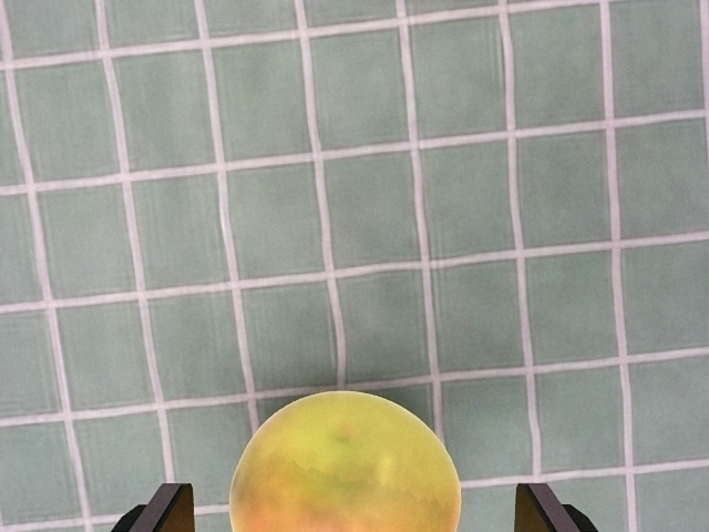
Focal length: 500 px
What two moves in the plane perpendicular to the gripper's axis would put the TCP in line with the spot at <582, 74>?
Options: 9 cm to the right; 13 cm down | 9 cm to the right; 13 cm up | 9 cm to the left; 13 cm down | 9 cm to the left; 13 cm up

9 cm to the right; 13 cm up

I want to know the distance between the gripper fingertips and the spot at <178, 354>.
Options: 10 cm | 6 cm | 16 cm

10 cm

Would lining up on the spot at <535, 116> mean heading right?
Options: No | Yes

Yes

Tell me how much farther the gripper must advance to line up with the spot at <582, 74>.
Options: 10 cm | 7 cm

7 cm

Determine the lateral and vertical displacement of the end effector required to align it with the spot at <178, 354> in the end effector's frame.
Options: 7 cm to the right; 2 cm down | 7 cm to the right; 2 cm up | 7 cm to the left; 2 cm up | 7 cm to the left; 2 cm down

7 cm to the left; 2 cm up

